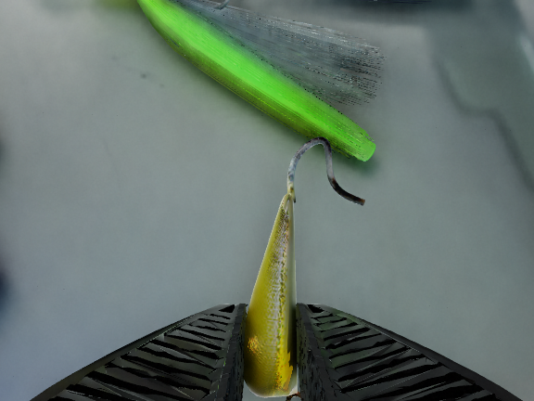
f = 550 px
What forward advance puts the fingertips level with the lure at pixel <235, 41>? About 8 cm
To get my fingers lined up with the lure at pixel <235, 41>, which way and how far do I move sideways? Left 1 cm
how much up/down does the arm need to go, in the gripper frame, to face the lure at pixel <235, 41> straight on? Up 5 cm
